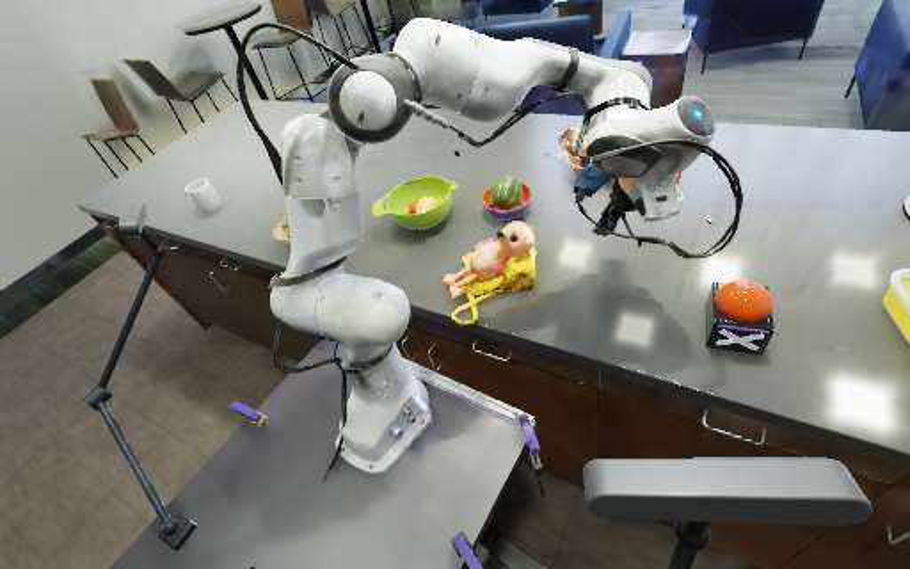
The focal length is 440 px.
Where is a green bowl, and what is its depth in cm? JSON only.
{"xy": [411, 189], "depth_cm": 131.8}
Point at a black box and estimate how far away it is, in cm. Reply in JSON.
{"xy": [740, 317], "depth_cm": 76.9}
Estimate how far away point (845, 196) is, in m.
1.029
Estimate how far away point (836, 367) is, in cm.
76.1
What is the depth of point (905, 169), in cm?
104.9
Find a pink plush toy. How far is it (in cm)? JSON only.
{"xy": [498, 255], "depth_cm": 100.2}
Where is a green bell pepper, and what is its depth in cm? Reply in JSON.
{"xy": [505, 187], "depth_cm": 117.8}
